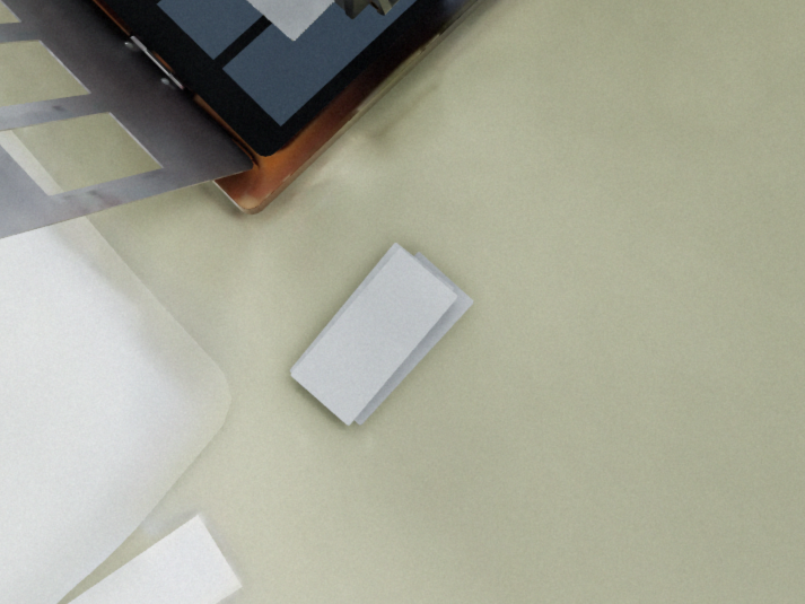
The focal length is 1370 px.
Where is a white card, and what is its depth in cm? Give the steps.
Pixel: (362, 351)
Edges: (319, 400), (428, 271)
Size in pixels = √((428 - 319)² + (400 - 271)²) = 169 px
True size ≈ 7.5 cm
Depth = focal length × true size / size in pixels = 1370 × 7.5 / 169 = 60.8 cm
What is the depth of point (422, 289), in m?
0.610
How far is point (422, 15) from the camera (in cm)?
64.5
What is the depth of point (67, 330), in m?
0.611
